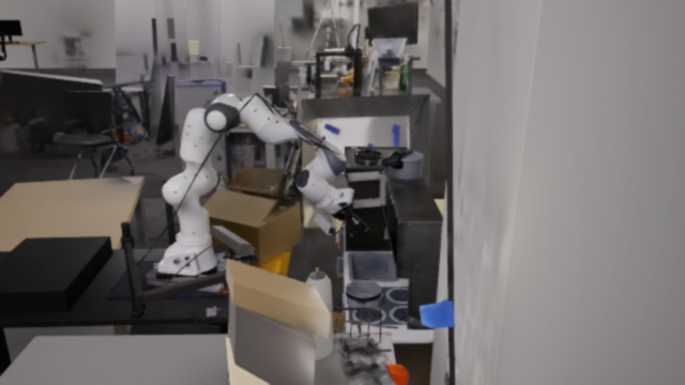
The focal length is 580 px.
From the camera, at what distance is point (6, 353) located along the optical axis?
242.5cm

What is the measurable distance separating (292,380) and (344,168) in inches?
43.01

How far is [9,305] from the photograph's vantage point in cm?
206.0

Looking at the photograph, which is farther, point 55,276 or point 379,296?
point 55,276

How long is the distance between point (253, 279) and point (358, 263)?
1.321 m

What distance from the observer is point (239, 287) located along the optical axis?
1104 millimetres

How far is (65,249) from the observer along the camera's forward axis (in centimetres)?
237.2

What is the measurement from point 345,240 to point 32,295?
118.4cm

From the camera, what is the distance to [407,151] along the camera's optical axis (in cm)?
215.1

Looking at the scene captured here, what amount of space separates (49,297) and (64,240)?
1.520ft

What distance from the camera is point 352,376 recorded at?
131.3 cm

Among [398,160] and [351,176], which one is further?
[351,176]

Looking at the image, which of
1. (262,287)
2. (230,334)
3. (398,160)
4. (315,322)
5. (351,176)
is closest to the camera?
(315,322)

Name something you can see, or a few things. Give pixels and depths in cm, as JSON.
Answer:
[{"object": "open carton", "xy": [263, 292], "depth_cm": 107.1}, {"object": "open box", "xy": [290, 363], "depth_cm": 105.7}, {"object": "grey pot", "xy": [362, 293], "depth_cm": 207.5}]

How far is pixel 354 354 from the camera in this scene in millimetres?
1393

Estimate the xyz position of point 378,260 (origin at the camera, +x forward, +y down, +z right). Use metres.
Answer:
(2.408, 0.283, 0.149)

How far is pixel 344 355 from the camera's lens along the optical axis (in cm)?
139.0

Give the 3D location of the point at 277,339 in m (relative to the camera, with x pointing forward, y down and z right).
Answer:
(1.066, 0.271, -0.119)
